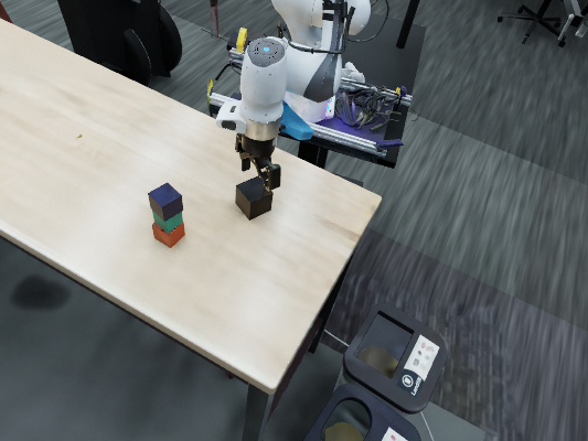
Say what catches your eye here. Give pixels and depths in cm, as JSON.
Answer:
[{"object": "green block", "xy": [166, 227], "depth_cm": 98.0}, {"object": "dark blue block", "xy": [160, 202], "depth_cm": 92.3}, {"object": "black block", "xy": [249, 192], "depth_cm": 107.3}]

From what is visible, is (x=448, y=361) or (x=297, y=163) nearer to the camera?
(x=297, y=163)

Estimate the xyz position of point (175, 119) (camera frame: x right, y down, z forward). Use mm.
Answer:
(-341, -292, 1303)

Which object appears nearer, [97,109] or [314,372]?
[97,109]

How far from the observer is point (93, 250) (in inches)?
39.48

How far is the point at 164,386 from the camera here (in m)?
1.81

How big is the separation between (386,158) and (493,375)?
1250 mm

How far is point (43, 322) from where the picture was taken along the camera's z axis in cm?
191.4

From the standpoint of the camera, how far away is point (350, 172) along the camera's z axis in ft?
8.79

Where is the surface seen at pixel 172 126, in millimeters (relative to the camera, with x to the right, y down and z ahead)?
(-345, -269, 1284)

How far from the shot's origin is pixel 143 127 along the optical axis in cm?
126.7

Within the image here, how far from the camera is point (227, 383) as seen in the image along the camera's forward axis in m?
1.84

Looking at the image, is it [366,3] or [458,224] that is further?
[458,224]

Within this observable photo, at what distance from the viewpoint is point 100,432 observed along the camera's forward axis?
1.68 meters

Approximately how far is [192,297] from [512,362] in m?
1.69

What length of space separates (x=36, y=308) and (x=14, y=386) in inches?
13.08

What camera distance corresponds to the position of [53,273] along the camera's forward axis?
205.7cm

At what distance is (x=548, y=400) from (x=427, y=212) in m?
1.09
